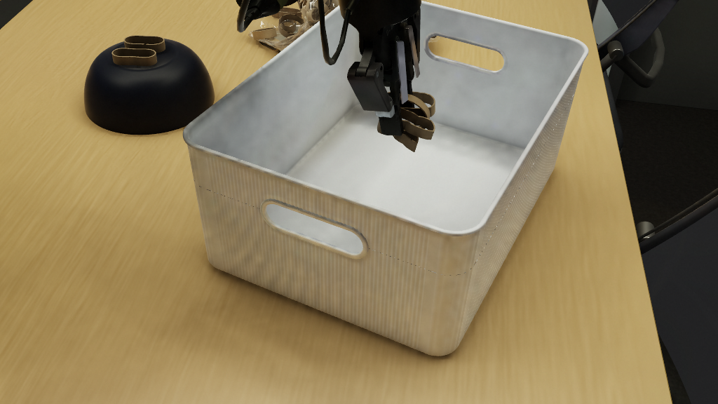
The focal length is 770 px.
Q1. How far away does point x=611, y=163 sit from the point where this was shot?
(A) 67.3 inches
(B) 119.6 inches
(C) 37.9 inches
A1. C

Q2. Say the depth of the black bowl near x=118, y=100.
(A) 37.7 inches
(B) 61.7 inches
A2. A

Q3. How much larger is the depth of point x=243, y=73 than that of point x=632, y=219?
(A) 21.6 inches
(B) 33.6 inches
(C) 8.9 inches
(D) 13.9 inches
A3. C

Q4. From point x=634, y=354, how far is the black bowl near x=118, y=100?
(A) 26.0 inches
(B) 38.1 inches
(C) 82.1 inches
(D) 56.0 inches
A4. A

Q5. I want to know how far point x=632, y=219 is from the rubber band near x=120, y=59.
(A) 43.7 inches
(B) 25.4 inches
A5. B

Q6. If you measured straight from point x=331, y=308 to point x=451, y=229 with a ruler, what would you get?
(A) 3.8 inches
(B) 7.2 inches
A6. B

